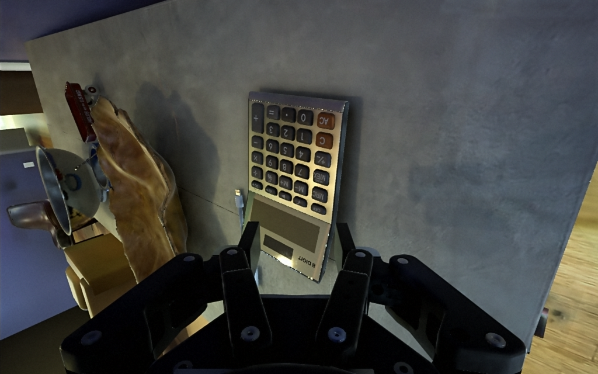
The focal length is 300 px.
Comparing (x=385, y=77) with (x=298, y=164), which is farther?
(x=298, y=164)

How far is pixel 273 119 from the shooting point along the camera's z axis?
0.25 m

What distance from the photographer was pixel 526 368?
0.90m

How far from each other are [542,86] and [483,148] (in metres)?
0.04

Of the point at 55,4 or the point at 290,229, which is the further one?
the point at 55,4

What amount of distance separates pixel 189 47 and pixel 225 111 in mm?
83

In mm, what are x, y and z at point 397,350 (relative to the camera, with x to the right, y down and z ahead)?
(29, 49, 90)

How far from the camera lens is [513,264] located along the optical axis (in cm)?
16.7

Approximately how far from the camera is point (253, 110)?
0.26 meters

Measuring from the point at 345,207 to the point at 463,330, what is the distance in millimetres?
145

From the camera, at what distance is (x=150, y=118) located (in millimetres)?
425

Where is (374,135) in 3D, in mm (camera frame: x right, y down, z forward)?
(51, -34, 203)

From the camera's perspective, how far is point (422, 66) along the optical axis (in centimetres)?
17.2

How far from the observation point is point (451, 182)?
178 mm

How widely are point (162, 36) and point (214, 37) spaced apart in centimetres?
10.3

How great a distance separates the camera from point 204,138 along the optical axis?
345 millimetres

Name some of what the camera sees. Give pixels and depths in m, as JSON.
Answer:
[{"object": "wooden plate", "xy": [143, 173], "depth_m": 0.445}, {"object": "red toy wagon", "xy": [75, 93], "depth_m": 0.507}, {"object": "calculator", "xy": [289, 193], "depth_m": 0.253}, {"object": "metal bowl", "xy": [84, 198], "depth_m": 0.617}]

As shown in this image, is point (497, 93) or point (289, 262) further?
point (289, 262)
